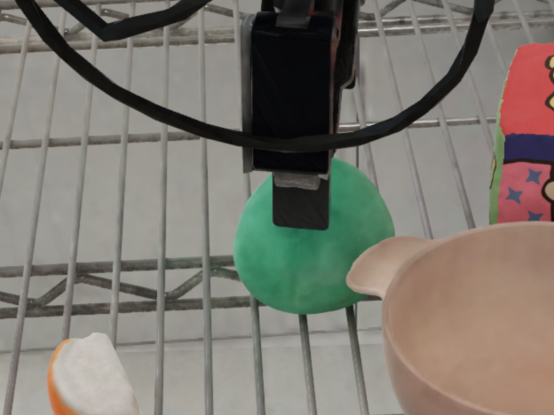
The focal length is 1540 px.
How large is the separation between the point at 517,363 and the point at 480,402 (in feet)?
0.087

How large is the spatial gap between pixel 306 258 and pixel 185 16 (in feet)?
0.593

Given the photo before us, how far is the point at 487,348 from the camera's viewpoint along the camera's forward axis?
2.018ft

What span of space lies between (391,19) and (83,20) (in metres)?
0.484

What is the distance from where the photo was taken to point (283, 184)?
56.6cm

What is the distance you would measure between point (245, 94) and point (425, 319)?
0.424 feet

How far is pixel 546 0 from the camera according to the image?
0.927m

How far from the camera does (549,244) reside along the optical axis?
60.9cm

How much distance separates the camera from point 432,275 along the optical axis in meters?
0.599

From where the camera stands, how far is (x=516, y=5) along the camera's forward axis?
893mm

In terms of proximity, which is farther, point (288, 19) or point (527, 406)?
point (527, 406)

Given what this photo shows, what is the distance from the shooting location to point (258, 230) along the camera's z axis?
63.1 centimetres

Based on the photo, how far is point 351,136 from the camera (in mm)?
526

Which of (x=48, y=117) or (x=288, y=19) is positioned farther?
(x=48, y=117)

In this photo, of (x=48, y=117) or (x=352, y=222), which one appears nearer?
(x=352, y=222)

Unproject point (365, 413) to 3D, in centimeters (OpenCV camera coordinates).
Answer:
(3.4, 8.0, 59.7)

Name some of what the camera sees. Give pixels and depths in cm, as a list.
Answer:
- bowl (526, 405): 59.6 cm

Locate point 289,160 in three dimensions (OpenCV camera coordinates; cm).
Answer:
(0.4, -1.6, 53.9)
